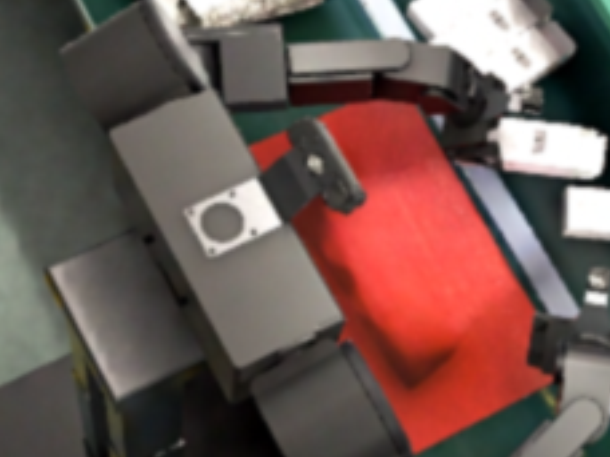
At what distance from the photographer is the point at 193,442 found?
2.445m

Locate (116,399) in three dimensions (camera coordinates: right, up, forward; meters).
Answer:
(-0.179, -0.162, 1.439)

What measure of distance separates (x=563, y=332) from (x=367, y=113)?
47.9cm

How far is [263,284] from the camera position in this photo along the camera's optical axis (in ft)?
4.502

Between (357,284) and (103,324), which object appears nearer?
(103,324)

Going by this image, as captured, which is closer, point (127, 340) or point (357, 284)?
point (127, 340)

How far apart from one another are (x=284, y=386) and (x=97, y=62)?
36.1 centimetres

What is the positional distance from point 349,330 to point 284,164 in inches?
24.67

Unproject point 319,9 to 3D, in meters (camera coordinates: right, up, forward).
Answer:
(0.021, 0.312, 2.172)

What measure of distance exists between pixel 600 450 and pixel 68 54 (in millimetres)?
903

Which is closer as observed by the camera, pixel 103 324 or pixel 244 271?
pixel 244 271

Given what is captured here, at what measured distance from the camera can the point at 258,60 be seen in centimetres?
183.0

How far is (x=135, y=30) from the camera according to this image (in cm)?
145.4

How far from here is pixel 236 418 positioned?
246.7 cm

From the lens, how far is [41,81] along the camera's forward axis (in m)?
2.936

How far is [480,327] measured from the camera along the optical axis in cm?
199.7

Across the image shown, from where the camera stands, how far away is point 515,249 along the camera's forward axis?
2047 mm
